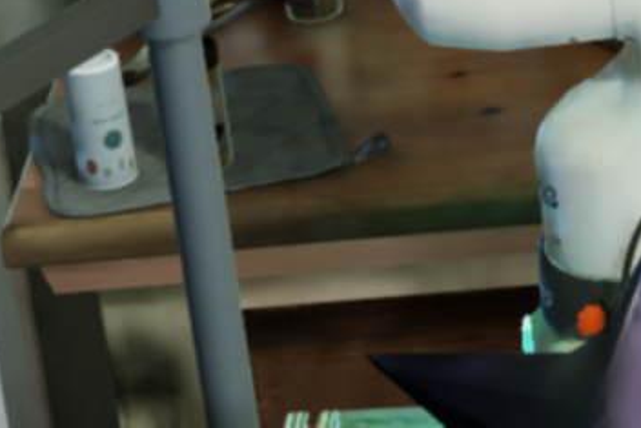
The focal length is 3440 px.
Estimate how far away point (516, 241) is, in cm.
238.7
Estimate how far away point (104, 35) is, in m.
1.820
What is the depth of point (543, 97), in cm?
248.6
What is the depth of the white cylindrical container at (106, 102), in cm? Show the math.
True size ≈ 4.0 cm
Edges: (71, 125), (127, 116)
Size in the image = √((127 − 71)² + (125 − 116)²) = 57 px
Depth = focal length × true size ÷ size in the image = 3440 × 4.0 ÷ 57 = 241.4 cm
